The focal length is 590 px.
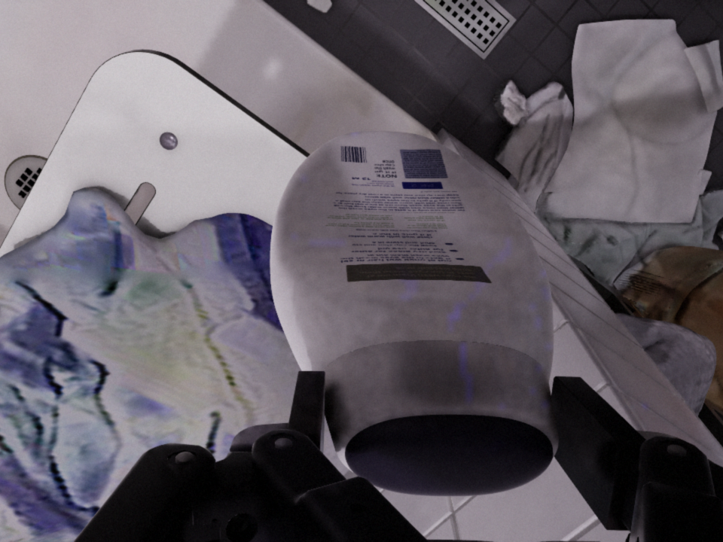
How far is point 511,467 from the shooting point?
0.143m

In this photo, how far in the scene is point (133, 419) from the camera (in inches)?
19.72

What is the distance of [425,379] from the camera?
0.149 metres

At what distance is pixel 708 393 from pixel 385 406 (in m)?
0.832

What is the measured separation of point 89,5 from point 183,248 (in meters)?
0.574

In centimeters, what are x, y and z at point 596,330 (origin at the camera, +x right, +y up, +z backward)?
(19.1, -4.9, -48.8)

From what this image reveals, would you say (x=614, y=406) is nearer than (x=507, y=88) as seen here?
Yes

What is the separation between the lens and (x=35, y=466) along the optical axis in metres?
0.498

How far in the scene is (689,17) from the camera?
91.6 centimetres

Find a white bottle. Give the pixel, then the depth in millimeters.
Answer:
[367, 270], 198 millimeters

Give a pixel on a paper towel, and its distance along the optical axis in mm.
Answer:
[630, 172], 956 mm

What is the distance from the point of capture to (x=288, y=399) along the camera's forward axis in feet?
1.661

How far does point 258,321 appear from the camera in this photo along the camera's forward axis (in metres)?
0.500

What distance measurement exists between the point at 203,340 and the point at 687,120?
879mm

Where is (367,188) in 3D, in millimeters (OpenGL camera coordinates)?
(3, 39, -283)

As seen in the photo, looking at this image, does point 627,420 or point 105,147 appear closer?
point 627,420

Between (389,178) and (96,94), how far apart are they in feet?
0.961

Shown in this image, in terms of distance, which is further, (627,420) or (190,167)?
(190,167)

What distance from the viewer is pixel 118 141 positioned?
476 millimetres
